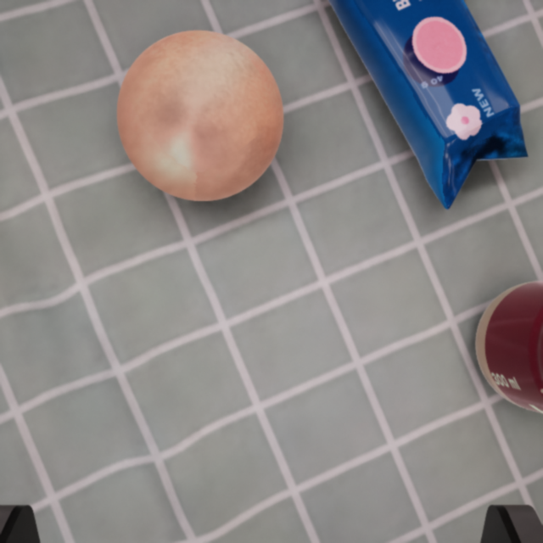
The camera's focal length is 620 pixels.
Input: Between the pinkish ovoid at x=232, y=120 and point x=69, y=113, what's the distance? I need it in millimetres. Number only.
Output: 89
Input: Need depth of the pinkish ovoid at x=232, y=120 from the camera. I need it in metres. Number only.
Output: 0.207
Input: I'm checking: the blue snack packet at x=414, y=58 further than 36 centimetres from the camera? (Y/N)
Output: N
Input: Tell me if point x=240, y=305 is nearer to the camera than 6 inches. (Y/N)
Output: N
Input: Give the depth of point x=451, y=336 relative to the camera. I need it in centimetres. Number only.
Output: 27.4
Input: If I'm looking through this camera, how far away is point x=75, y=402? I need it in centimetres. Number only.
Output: 25.1
